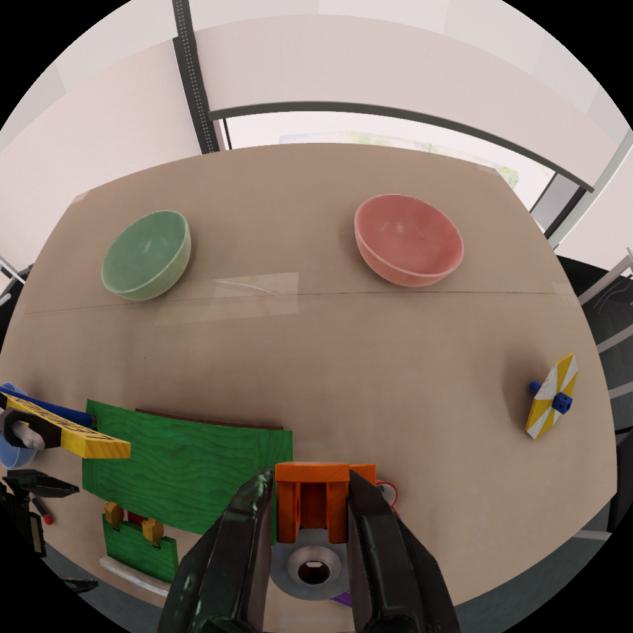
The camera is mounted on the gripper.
If I'm looking through this camera, how far away is the parasol at column 539, row 421? I need it in centimeters.
around 18.9 cm
How far is the pink bowl at column 415, row 234 from the end effector fingertips? I need it in centimeters.
around 32.1 cm
Is the fingertip distance to the green bowl at column 138, row 247 shorter than 79 cm? Answer yes or no.
yes
How far sideways must you move the gripper to be aligned with the parasol at column 539, row 421? I need it in centimeters.
25.2 cm right
